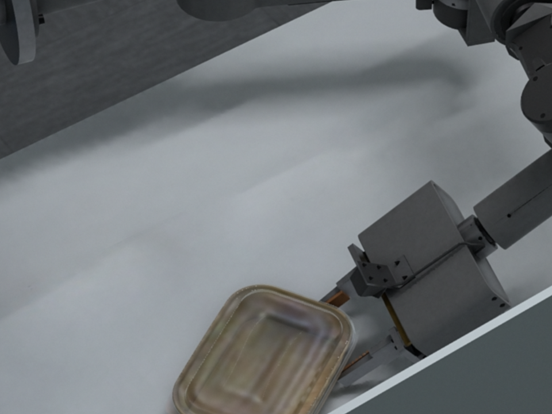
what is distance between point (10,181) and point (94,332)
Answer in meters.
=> 0.21 meters
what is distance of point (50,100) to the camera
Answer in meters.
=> 3.18 meters
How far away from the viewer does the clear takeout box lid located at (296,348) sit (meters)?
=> 1.75 meters
